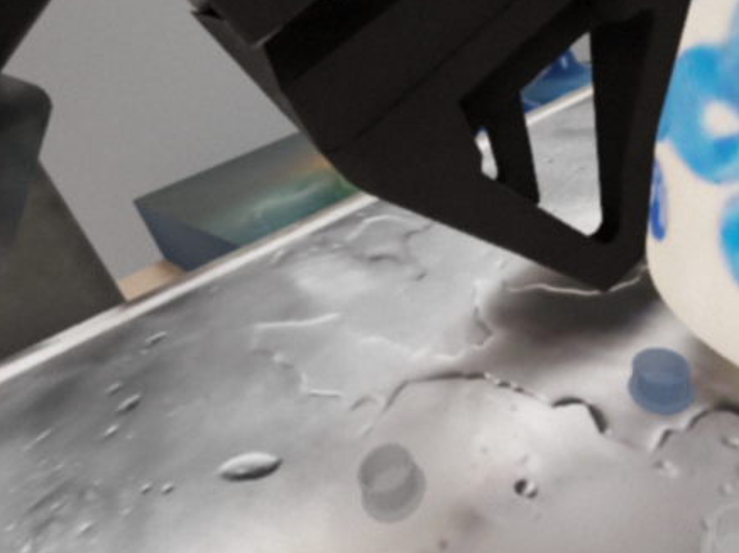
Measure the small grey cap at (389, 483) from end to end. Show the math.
Actual span ≈ 2.4 cm
Edges: (373, 450), (407, 517)
Span in the image = √((407 - 373)² + (517 - 450)²) = 75 px
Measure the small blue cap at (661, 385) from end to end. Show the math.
Actual span ≈ 2.4 cm
Edges: (661, 348), (661, 413)
Span in the image = 413 - 348 = 65 px
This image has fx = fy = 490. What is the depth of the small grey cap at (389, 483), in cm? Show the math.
Depth = focal length × actual span / span in the image = 490 × 2.4 / 75 = 15.7 cm
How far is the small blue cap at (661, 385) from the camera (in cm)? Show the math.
Depth = focal length × actual span / span in the image = 490 × 2.4 / 65 = 18.1 cm
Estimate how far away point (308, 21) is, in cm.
6.2
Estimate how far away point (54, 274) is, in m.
0.358
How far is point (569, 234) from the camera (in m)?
0.098
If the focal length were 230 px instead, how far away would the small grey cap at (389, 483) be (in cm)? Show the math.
Depth = focal length × actual span / span in the image = 230 × 2.4 / 75 = 7.4 cm
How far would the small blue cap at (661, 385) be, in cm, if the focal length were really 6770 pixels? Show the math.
Depth = focal length × actual span / span in the image = 6770 × 2.4 / 65 = 250.0 cm
